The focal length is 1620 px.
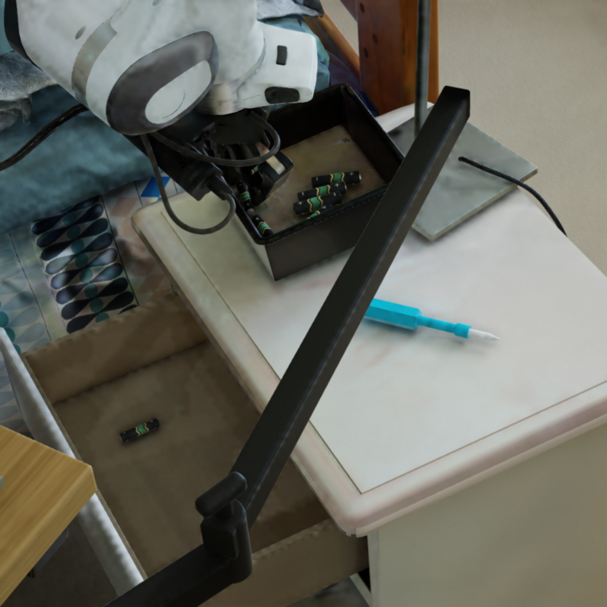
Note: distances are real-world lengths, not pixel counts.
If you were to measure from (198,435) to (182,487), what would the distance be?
6.9 cm

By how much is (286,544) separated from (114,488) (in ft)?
0.793

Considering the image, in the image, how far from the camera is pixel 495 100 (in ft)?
9.441

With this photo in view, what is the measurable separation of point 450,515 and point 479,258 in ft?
0.891

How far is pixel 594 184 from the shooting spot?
2699 millimetres

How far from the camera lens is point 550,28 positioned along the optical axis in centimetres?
302.0

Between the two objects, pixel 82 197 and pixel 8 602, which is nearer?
pixel 82 197

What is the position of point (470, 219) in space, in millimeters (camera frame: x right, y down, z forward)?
(168, -85, 1631)

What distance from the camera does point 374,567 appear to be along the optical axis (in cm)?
146.8

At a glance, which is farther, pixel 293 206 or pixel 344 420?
pixel 293 206

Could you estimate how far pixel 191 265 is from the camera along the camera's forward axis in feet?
5.289

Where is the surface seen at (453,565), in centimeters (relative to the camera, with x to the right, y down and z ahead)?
(14.1, 24.5, 151.6)

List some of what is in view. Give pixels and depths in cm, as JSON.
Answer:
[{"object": "small battery", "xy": [134, 431], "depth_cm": 166.2}, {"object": "toy screwdriver", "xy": [398, 319], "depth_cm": 151.7}]

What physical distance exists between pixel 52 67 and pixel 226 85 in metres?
0.154

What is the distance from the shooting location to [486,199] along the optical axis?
163.0 centimetres

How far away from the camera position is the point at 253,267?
1.601 meters

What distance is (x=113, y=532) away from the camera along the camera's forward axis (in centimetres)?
145.3

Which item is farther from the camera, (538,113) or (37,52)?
(538,113)
